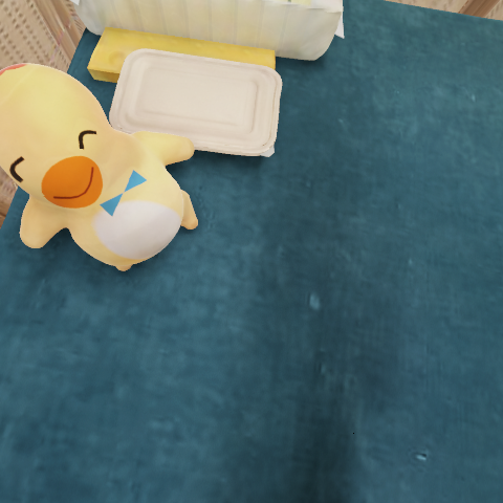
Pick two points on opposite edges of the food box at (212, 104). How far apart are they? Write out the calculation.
Real size ≈ 18.9 cm
Endpoints: (115, 90), (278, 114)
Size in pixels = √((278 − 115)² + (114 − 90)²) = 165 px
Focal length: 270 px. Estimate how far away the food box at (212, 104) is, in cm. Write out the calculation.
Depth = focal length × real size ÷ size in pixels = 270 × 18.9 ÷ 165 = 30.9 cm
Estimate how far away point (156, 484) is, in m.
0.24
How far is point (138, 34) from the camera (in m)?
0.35
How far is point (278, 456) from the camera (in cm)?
25.4
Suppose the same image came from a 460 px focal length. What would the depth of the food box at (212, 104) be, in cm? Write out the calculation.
Depth = focal length × real size ÷ size in pixels = 460 × 18.9 ÷ 165 = 52.7 cm
